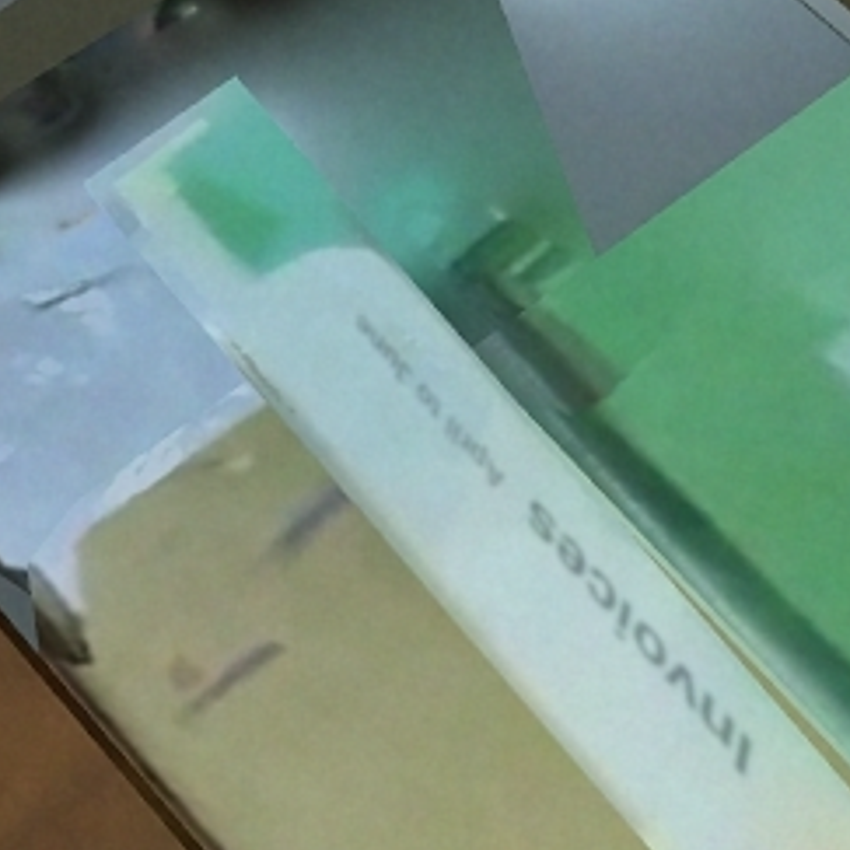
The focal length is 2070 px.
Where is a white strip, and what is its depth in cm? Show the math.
Position in the image: (456, 428)
Opposite edges: (413, 576), (558, 451)
Span in pixels = √((558 − 413)² + (576 − 451)²) = 191 px
True span ≈ 5.2 cm
Distance from the camera = focal length × true span ÷ span in pixels = 2070 × 5.2 ÷ 191 = 56.4 cm
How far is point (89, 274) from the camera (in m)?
0.619
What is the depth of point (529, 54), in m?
0.647
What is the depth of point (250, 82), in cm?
64.4
